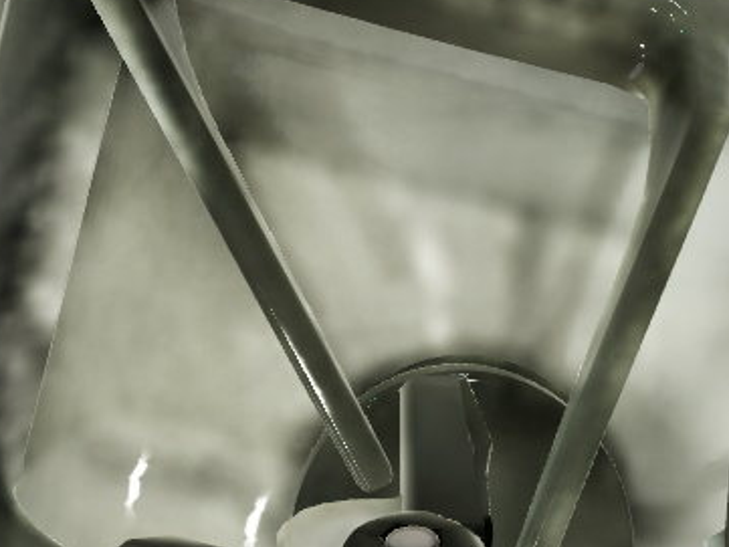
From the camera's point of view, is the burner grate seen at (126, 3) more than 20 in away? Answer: No.
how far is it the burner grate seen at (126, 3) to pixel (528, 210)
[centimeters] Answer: Just about 9.9 cm.
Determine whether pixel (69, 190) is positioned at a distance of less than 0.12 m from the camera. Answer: No.
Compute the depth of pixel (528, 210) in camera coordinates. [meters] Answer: About 0.297 m.
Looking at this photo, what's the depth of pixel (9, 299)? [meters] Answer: Roughly 0.274 m from the viewpoint.
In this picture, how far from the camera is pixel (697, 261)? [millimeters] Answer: Roughly 303 mm.
